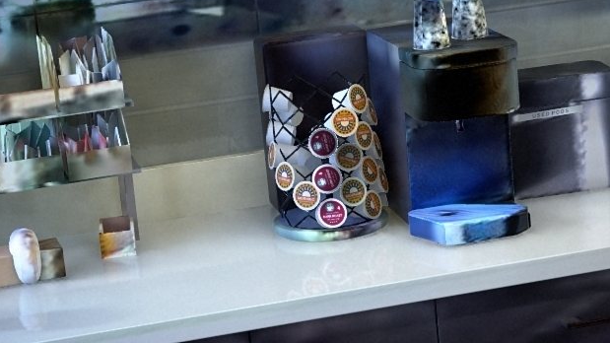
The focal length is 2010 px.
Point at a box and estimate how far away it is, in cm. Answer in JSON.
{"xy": [2, 262], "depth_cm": 336.4}
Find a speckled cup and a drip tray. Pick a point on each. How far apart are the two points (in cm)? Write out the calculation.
Speckled cup: pixel (468, 6), depth ≈ 343.1 cm
Drip tray: pixel (503, 224), depth ≈ 338.7 cm
Difference in the image plane ≈ 37.3 cm
Depth difference = 343.1 − 338.7 = 4.4 cm
Distance = √(difference in the image plane² + depth difference²) = √(37.3² + 4.4²) = 37.6 cm
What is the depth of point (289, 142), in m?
3.525
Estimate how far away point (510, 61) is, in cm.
336.8
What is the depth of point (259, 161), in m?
3.731
